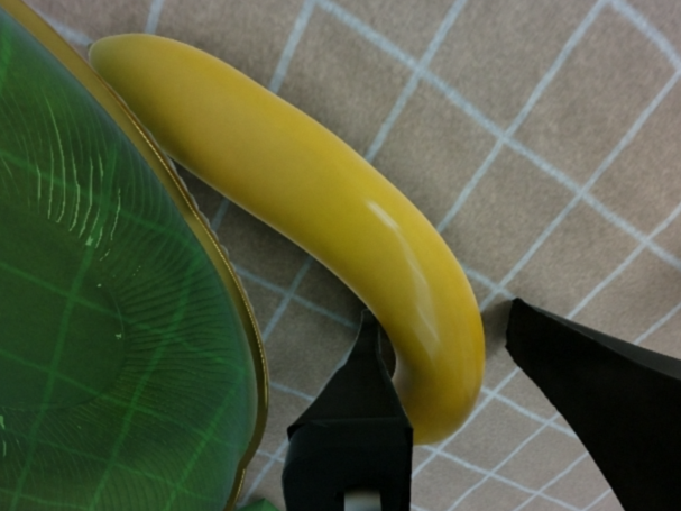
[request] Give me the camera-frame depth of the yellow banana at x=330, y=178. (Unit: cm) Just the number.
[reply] 6.5
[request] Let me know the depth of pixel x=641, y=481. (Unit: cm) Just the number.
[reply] 6.7
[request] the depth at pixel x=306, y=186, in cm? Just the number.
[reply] 6.5
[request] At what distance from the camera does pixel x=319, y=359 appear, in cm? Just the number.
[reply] 12.6
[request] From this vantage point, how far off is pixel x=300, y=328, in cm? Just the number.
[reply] 11.9
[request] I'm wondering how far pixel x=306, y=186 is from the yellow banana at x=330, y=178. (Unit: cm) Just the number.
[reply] 0.6
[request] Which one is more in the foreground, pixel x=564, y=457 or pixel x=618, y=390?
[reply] pixel x=618, y=390
